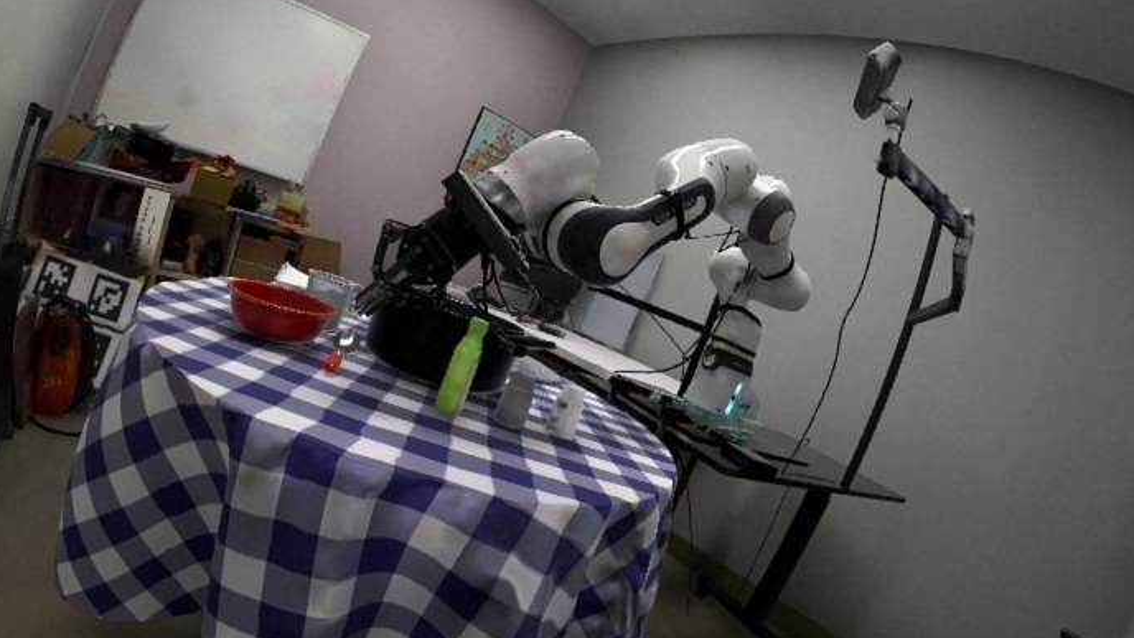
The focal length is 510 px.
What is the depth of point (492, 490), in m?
0.439
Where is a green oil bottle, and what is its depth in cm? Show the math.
Pixel: (454, 398)
Edges: (445, 413), (480, 318)
Apparent size = sqrt((480 - 445)**2 + (413 - 318)**2) = 101 px
Actual size ~ 12.2 cm
Distance = focal length * actual size / apparent size = 510 * 12.2 / 101 = 61.6 cm
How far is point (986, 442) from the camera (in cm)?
141.7
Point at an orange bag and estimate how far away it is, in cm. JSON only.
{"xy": [56, 356], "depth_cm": 106.2}
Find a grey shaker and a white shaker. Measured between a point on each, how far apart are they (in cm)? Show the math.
Grey shaker: pixel (508, 403), depth ~ 64.3 cm
White shaker: pixel (571, 398), depth ~ 68.9 cm
Gap in the image plane ~ 8.0 cm
Depth gap = 68.9 - 64.3 = 4.6 cm
Straight-line distance = sqrt(gap in the image plane**2 + depth gap**2) = sqrt(8.0**2 + 4.6**2) = 9.2 cm
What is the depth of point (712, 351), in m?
1.137
